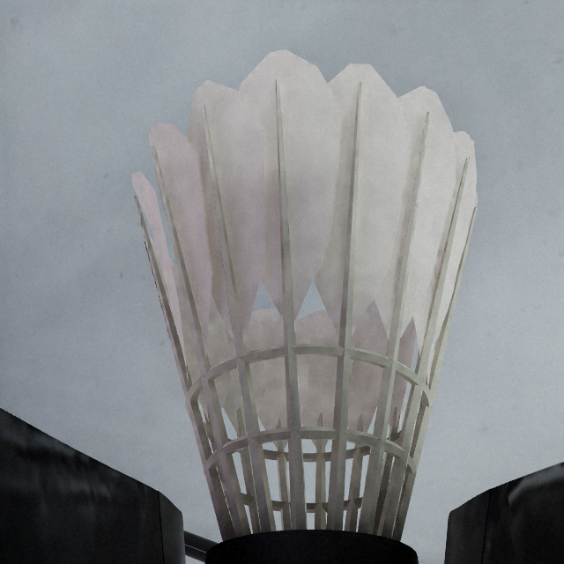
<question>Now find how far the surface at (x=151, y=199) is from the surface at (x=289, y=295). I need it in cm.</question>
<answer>3.5cm.</answer>
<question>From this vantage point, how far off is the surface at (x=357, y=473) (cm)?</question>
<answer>9.4cm.</answer>
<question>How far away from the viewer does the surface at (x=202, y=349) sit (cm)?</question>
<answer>8.1cm.</answer>
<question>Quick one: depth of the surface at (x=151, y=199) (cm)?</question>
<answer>9.8cm.</answer>
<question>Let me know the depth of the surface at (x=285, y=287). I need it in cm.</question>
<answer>7.6cm.</answer>
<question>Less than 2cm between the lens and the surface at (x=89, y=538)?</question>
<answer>No.</answer>
